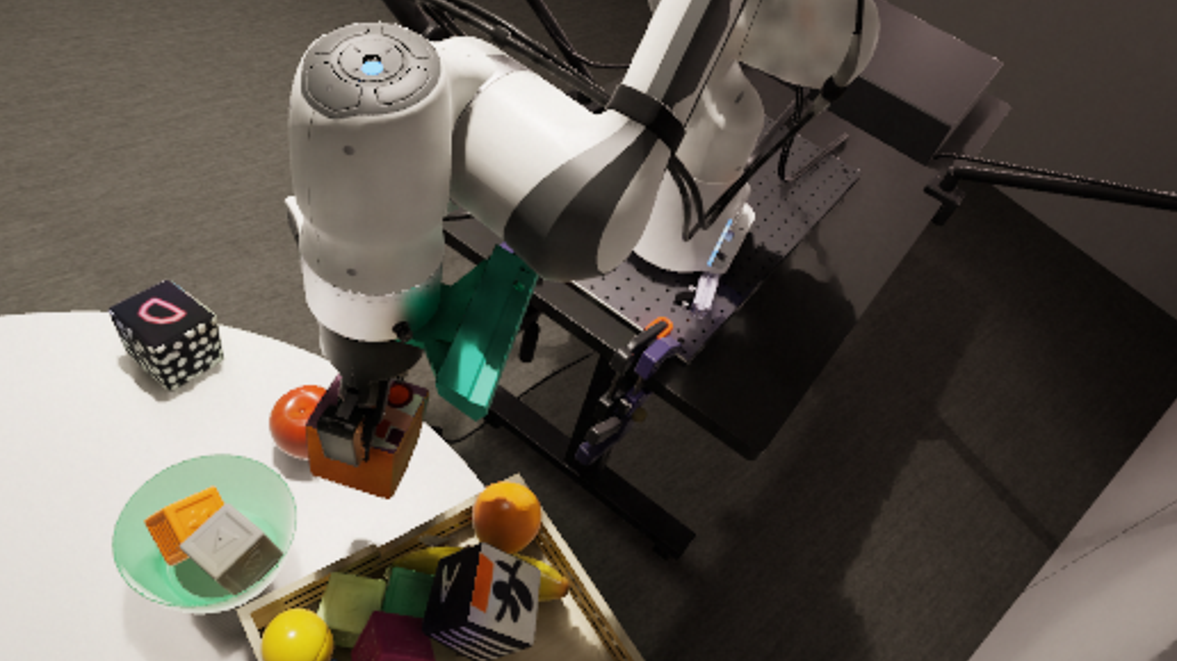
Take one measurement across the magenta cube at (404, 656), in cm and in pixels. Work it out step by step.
Actual size ≈ 7.9 cm
Endpoints: (351, 653), (435, 659)
Size in pixels = √((435 − 351)² + (659 − 653)²) = 84 px
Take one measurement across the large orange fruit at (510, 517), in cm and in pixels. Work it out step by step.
Actual size ≈ 6.9 cm
Endpoints: (474, 502), (537, 528)
Size in pixels = √((537 − 474)² + (528 − 502)²) = 68 px
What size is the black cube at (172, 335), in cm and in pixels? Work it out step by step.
Actual size ≈ 10.8 cm
Endpoints: (144, 289), (196, 375)
Size in pixels = √((196 − 144)² + (375 − 289)²) = 100 px
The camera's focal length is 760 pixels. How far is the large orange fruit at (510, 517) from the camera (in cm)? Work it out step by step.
Depth = focal length × actual size ÷ size in pixels = 760 × 6.9 ÷ 68 = 77.1 cm
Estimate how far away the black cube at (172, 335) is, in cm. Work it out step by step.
Depth = focal length × actual size ÷ size in pixels = 760 × 10.8 ÷ 100 = 82.1 cm
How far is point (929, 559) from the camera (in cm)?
184.5
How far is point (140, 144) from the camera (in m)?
2.109
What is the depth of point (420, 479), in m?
0.861
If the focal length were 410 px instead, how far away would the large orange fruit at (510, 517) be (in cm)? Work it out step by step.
Depth = focal length × actual size ÷ size in pixels = 410 × 6.9 ÷ 68 = 41.6 cm
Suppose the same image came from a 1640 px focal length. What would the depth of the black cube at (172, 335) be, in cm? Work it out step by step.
Depth = focal length × actual size ÷ size in pixels = 1640 × 10.8 ÷ 100 = 177.1 cm
